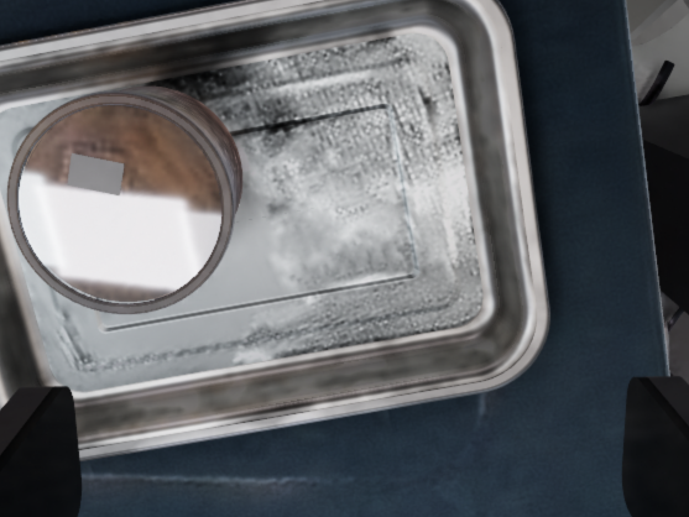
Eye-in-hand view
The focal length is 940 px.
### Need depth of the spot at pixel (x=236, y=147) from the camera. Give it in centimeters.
About 40 centimeters.

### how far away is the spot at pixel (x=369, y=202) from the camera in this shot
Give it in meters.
About 0.42 meters.

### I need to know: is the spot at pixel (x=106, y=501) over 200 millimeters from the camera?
Yes.

